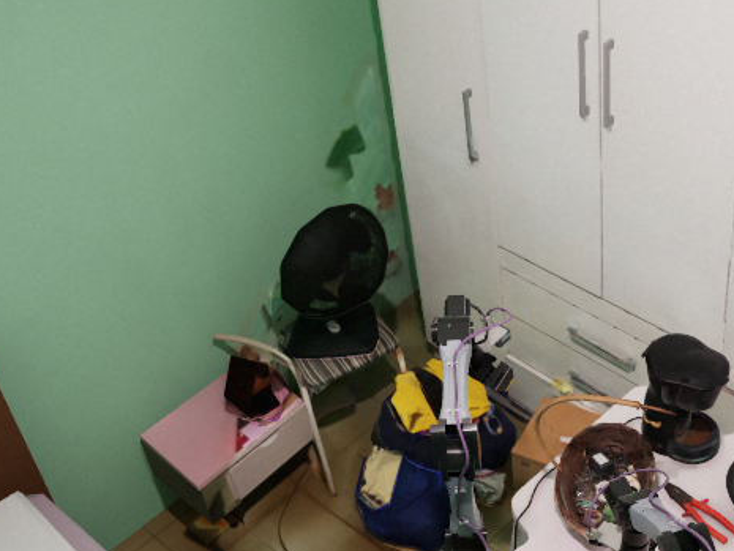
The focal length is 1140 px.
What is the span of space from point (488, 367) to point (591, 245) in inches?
26.53

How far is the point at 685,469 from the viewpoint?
263.9 centimetres

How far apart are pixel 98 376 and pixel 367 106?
121.5 centimetres

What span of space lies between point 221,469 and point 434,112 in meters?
1.186

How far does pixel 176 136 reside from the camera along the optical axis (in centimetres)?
315.2

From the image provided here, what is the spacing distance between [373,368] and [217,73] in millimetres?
1321

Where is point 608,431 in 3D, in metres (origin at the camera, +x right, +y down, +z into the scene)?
(0.578, 0.374, 2.700)

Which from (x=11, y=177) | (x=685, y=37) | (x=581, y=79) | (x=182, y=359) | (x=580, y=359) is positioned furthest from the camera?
(x=182, y=359)

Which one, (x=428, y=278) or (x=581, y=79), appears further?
(x=428, y=278)

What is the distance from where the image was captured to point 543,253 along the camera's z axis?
3127 mm

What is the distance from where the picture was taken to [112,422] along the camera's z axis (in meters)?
3.392

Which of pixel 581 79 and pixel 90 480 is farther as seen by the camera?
pixel 90 480

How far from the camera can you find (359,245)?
3339 millimetres

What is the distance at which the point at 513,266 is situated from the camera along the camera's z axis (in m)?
3.270

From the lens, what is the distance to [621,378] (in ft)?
10.373

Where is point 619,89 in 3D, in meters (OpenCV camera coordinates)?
(0.578, -0.427, 2.571)

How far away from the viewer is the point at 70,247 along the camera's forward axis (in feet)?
9.967
